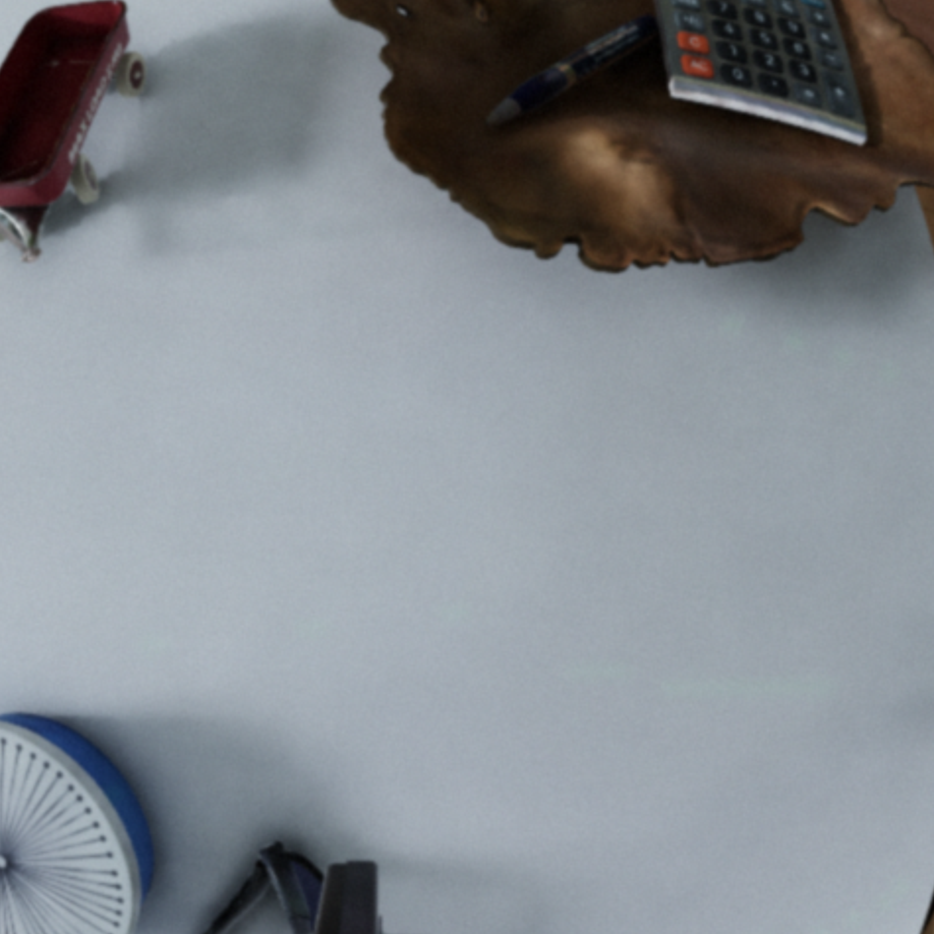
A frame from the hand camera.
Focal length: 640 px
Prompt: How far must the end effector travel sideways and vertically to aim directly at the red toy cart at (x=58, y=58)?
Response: left: 0.134m, up: 0.290m

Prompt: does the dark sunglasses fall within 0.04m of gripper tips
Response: nope

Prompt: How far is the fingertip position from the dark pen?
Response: 0.266m

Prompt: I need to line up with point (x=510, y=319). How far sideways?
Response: right: 0.052m

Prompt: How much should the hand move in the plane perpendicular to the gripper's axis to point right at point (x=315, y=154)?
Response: left: 0.020m, up: 0.233m

